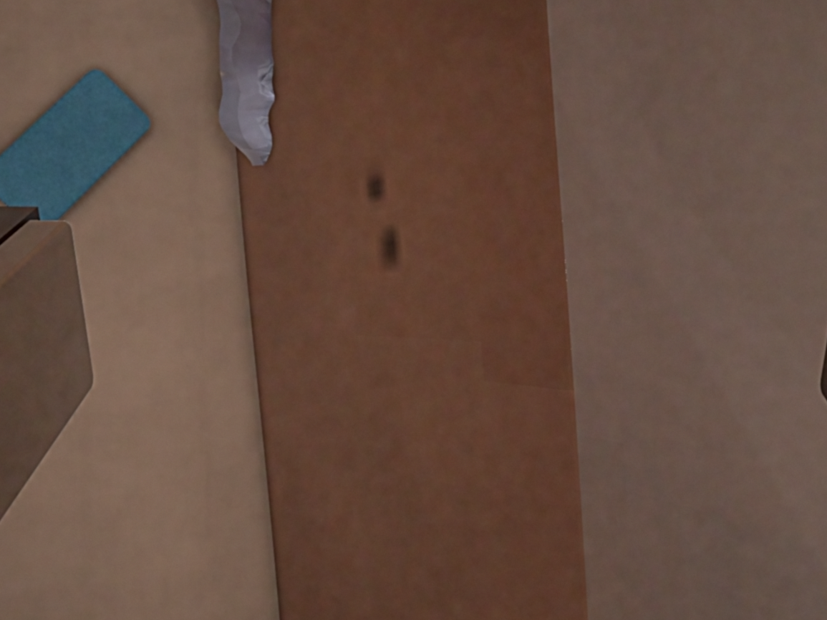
How far apart are the fingertips and pixel 517,154? Answer: around 0.43 metres
Identify whether pixel 726,429 is left or right of the gripper in the image. Answer: right
In the direction the gripper is pointing, how far off is pixel 726,429? Answer: around 0.26 metres
